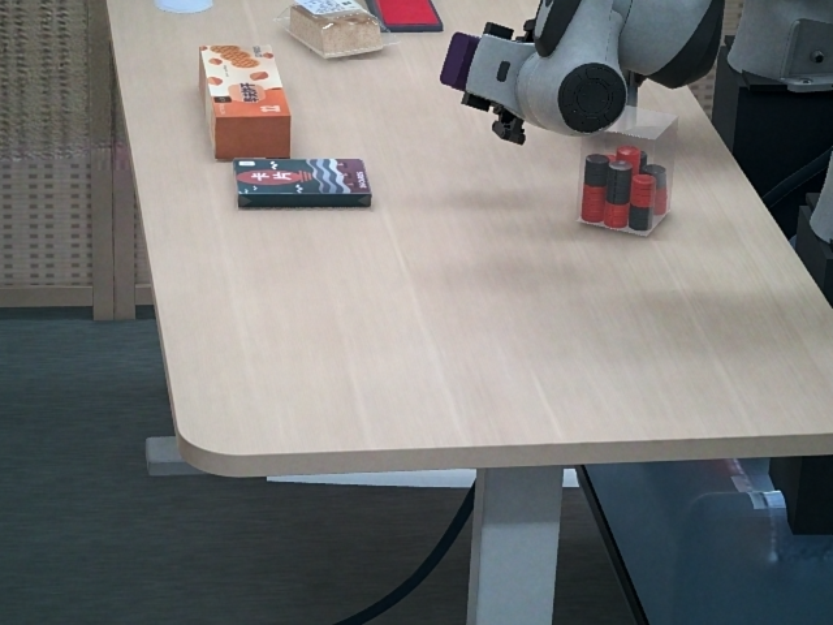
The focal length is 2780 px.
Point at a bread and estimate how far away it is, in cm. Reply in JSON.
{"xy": [342, 27], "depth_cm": 345.8}
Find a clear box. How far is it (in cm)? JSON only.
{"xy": [642, 146], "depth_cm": 298.8}
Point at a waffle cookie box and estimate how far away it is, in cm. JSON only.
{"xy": [257, 98], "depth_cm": 319.8}
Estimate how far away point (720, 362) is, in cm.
277.0
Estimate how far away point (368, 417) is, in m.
2.634
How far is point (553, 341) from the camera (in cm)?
279.4
